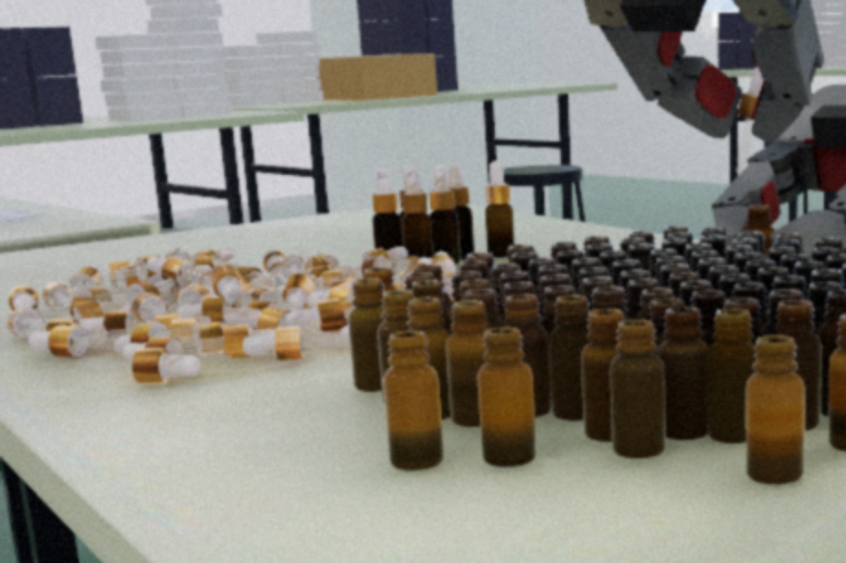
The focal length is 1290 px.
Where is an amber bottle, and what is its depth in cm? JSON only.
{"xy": [631, 392], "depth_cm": 55.2}
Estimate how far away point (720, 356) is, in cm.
56.6
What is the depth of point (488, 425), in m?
0.553
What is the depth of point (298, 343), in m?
0.754
